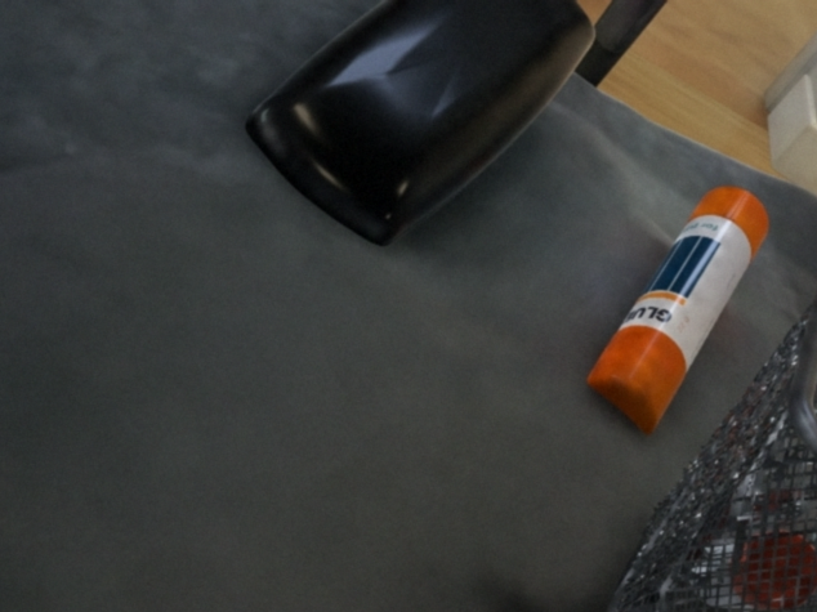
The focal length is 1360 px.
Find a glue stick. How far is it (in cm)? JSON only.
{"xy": [687, 282], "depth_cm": 44.6}
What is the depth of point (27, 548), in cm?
28.7
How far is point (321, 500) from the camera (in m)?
0.338
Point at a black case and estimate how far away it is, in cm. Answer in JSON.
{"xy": [370, 124], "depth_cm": 41.5}
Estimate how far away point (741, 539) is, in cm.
30.1
